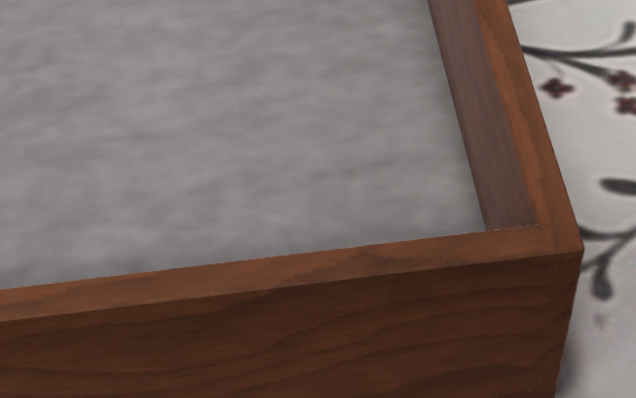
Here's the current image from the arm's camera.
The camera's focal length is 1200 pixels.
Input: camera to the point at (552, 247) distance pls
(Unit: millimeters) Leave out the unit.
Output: 120
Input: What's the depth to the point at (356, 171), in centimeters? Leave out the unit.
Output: 16.1
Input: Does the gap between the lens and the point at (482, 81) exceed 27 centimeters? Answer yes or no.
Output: No.
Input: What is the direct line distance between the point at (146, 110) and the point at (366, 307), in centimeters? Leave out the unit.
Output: 6.1
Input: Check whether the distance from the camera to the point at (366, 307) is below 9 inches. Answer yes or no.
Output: Yes.
